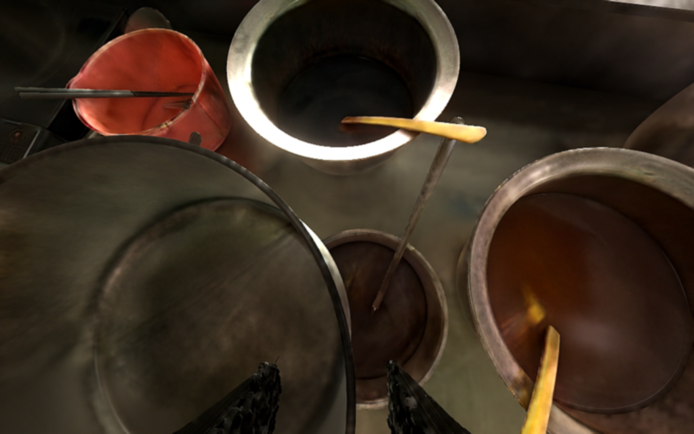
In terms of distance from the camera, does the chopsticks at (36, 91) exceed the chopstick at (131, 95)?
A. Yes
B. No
B
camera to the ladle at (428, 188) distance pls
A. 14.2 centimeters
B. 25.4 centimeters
B
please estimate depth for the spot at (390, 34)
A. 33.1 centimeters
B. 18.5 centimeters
A
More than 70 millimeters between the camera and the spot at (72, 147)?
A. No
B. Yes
B
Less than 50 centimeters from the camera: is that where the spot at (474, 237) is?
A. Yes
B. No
A
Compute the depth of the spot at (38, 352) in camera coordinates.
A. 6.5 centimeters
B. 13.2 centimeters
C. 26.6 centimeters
B
